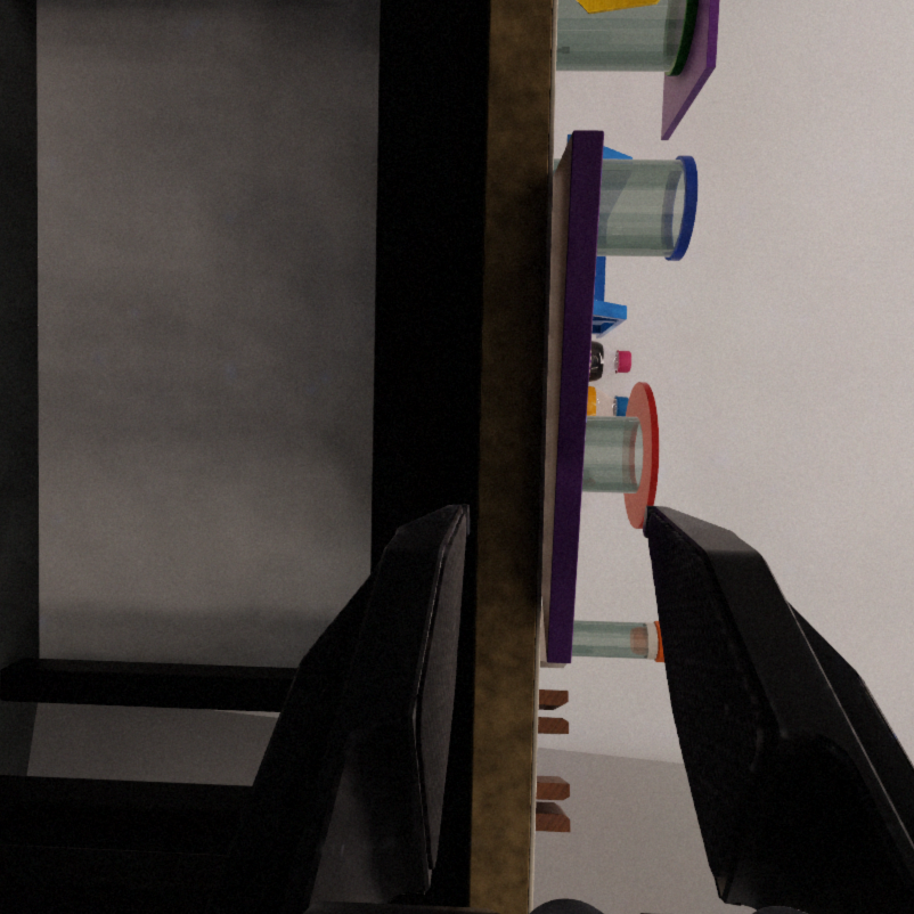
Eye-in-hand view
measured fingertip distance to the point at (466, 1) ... 16.0 cm.
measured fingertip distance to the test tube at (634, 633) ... 33.6 cm.
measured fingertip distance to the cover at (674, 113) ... 36.1 cm.
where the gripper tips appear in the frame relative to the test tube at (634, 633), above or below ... Above.
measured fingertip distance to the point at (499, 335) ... 5.0 cm.
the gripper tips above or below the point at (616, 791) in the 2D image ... Above.
